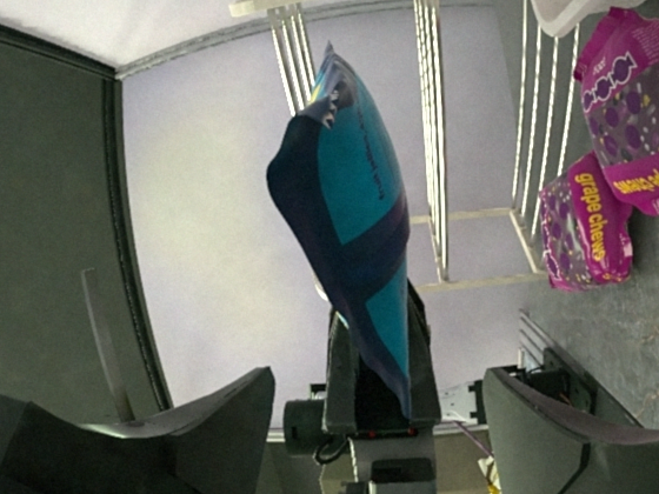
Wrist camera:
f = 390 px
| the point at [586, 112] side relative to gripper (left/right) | right |
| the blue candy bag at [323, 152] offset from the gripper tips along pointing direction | 4.2 centimetres |
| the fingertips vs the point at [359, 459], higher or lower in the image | higher |
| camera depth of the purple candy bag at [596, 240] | 34.3 centimetres |
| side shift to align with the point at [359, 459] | left: 1.4 centimetres |
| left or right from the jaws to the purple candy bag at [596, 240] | right |
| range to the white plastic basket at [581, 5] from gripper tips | 28.2 centimetres |
